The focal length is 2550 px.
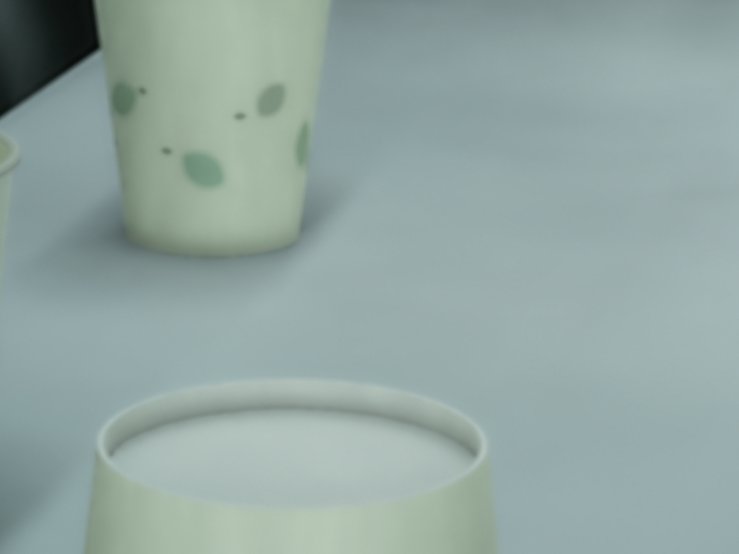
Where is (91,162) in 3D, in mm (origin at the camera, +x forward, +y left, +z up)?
(849, 92, 38)

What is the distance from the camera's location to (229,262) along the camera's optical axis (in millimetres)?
732

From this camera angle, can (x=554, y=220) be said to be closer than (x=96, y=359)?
No

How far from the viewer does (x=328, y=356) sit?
64.8 centimetres

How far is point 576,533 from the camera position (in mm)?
533

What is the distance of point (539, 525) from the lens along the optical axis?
53.7 cm

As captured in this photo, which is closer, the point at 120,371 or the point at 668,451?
the point at 668,451

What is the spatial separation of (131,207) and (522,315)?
13.0 cm

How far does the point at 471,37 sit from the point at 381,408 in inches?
29.05

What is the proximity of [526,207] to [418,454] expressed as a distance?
1.515 ft

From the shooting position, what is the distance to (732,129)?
91.7 centimetres

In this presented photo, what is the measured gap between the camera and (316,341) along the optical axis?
66.0cm

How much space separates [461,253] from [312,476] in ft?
1.360

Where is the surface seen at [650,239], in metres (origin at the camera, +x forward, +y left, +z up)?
(0.766, -0.084, 0.011)

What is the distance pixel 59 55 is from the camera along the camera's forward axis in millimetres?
1067

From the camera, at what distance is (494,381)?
63.1 centimetres

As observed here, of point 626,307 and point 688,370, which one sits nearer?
point 688,370

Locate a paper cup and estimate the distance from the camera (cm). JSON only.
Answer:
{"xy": [190, 35], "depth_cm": 71.4}
